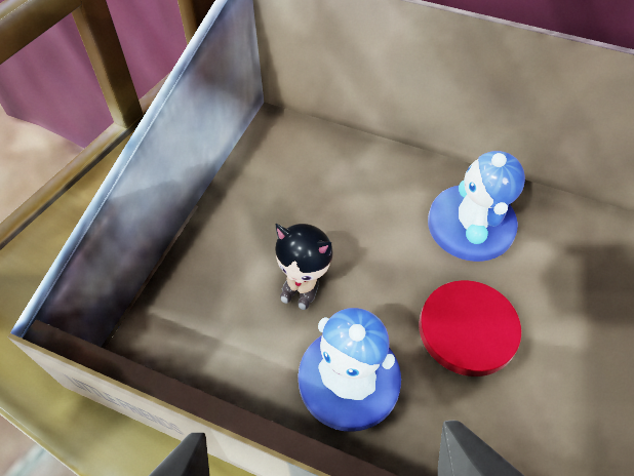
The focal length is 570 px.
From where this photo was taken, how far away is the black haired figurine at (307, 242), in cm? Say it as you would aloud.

twenty-four centimetres

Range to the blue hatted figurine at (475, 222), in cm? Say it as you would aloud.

twenty-eight centimetres

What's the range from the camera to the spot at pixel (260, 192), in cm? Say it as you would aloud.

thirty-one centimetres

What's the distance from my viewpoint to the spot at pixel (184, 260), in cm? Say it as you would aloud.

twenty-nine centimetres

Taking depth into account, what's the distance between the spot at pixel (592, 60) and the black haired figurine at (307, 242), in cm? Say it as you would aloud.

fifteen centimetres

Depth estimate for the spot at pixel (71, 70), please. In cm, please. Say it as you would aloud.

sixty centimetres

